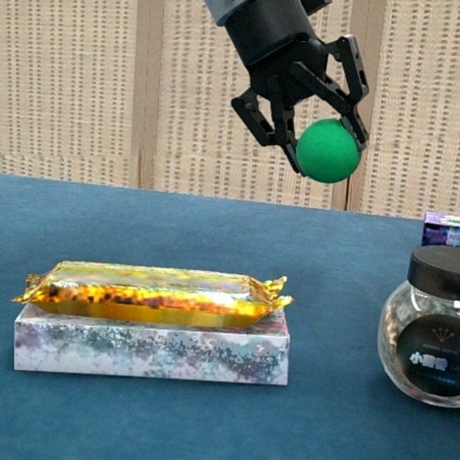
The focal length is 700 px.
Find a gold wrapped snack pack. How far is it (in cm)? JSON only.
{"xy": [144, 301], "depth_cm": 49.3}
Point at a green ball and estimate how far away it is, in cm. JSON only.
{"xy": [326, 145], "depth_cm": 65.3}
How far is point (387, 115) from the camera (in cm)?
141.8
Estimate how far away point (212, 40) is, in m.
1.550
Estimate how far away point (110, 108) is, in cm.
169.4
